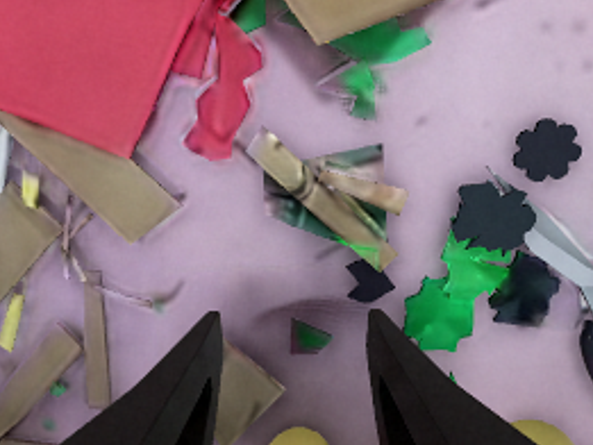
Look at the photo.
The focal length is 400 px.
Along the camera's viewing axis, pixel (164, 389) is 0.071 m out.
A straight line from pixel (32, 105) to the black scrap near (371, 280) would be 0.165 m long.
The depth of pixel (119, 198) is 0.175 m.
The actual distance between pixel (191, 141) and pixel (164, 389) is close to 0.125 m.
